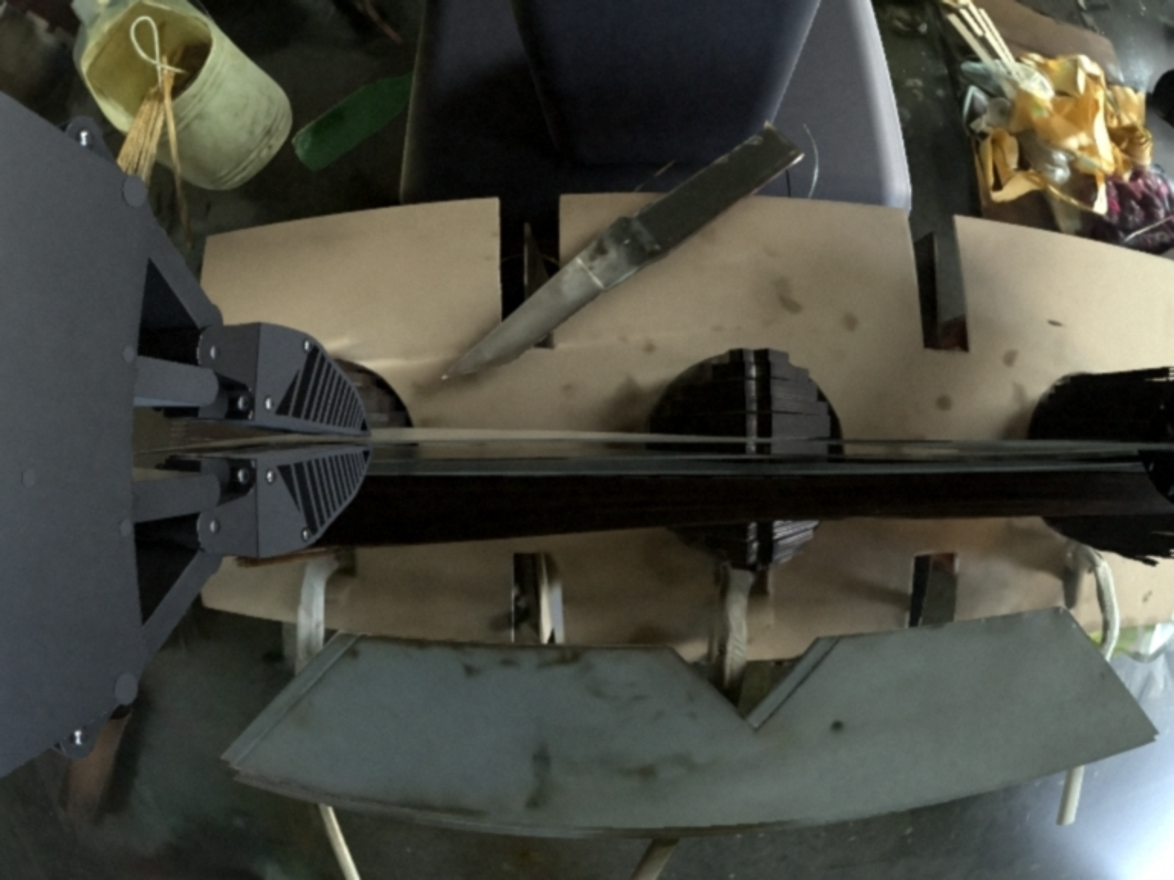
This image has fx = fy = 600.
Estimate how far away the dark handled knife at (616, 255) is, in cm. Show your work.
Real size ~ 2.3 cm
Opposite edges: (601, 233), (630, 276)
Size in pixels = sqrt((630 - 601)**2 + (276 - 233)**2) = 52 px
Depth = focal length * real size / size in pixels = 600 * 2.3 / 52 = 26.5 cm
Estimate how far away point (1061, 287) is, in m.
0.244
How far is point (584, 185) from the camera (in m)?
0.463
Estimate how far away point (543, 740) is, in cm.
22.1
